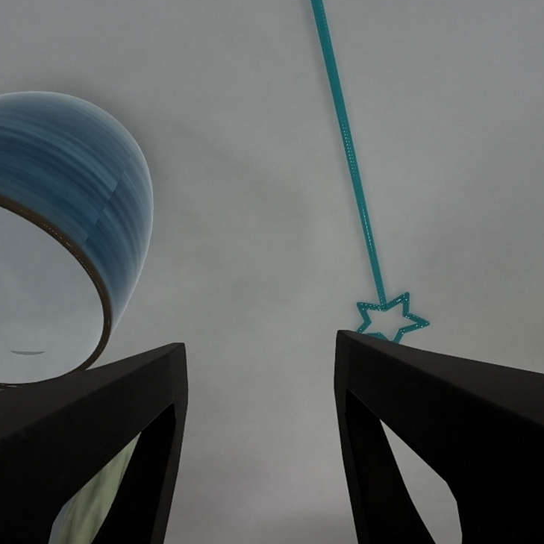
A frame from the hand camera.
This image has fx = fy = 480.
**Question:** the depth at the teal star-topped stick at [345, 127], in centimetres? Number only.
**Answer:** 19

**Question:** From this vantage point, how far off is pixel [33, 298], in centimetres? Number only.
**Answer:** 19

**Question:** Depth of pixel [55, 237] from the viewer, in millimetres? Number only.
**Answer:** 120

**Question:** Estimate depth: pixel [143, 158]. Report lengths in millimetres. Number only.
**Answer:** 189

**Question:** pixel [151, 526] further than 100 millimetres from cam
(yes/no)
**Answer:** No.

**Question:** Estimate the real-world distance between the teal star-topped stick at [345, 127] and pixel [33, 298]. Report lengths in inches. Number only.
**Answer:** 6

